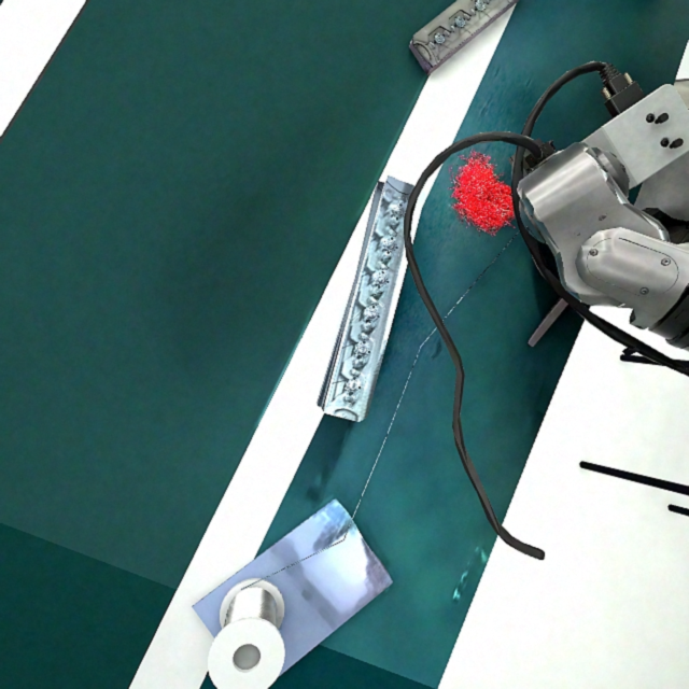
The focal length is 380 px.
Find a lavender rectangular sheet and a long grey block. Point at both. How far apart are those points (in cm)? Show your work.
Lavender rectangular sheet: at (310, 584), depth ≈ 34.5 cm
Long grey block: at (379, 282), depth ≈ 31.5 cm
Gap in the image plane ≈ 27.2 cm
Depth gap = 34.5 − 31.5 = 3.0 cm
Distance = √(gap in the image plane² + depth gap²) = √(27.2² + 3.0²) = 27.4 cm
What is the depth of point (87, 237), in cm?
33.3
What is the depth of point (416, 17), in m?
0.393
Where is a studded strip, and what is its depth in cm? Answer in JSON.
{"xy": [458, 39], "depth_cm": 38.4}
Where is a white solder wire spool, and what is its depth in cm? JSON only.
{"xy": [259, 613], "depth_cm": 30.2}
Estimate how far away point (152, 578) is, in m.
0.328
